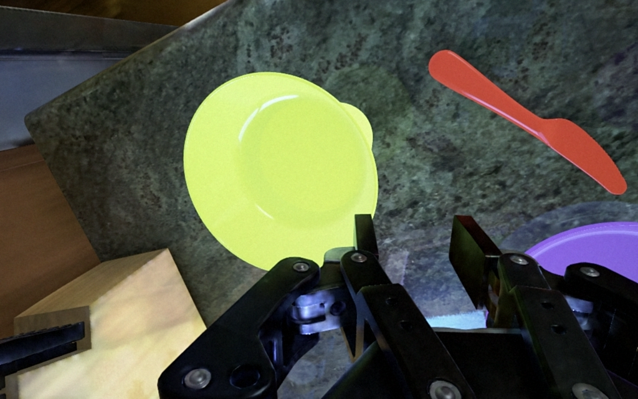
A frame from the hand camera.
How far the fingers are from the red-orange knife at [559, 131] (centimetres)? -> 19.4cm
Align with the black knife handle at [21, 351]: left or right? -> left
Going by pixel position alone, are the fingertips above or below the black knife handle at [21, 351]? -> above
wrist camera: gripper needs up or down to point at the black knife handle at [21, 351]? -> down
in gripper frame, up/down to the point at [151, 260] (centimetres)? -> 13.2cm down
